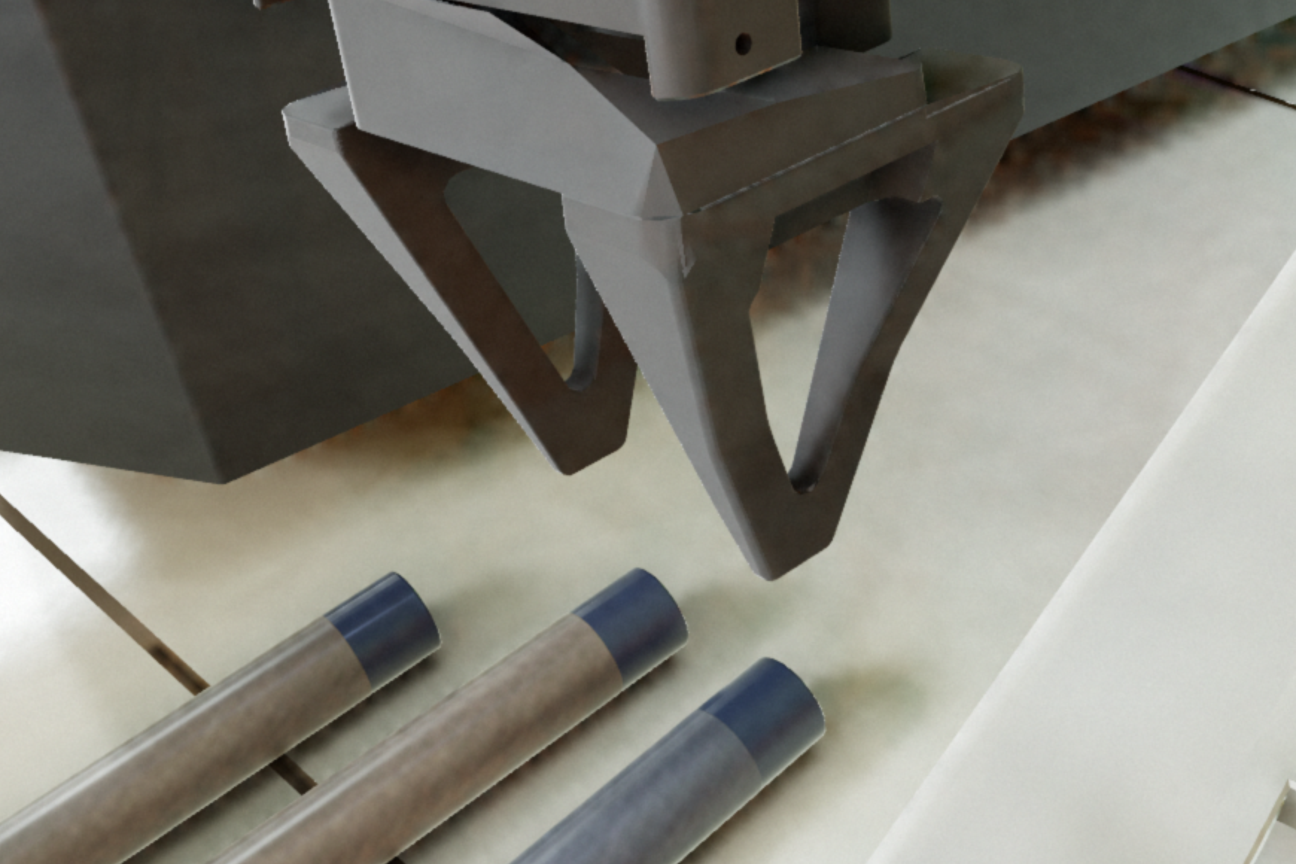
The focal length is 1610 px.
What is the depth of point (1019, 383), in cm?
47.7
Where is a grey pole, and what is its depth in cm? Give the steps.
Position in the image: (447, 763)
Opposite edges: (381, 740), (439, 823)
Size in the image = sqrt((439 - 381)**2 + (823 - 740)**2) = 101 px
Actual size ~ 2.4 cm
Distance from the camera = focal length * actual size / size in the image = 1610 * 2.4 / 101 = 38.3 cm
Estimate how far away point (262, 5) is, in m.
0.243
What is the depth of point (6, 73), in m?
0.347
